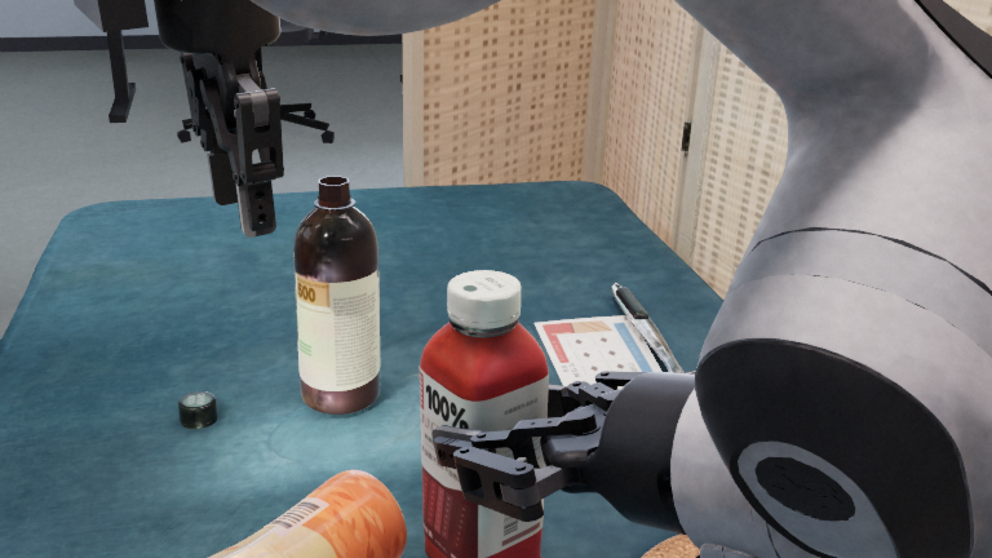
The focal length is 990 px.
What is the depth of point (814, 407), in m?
0.292
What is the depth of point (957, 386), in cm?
28.8
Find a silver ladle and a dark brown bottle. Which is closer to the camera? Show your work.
Silver ladle: pixel (623, 292), depth: about 100.8 cm
Dark brown bottle: pixel (348, 268), depth: about 75.5 cm
Compare the depths: 75.5 < 100.8
Closer: dark brown bottle
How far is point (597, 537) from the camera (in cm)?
67.5
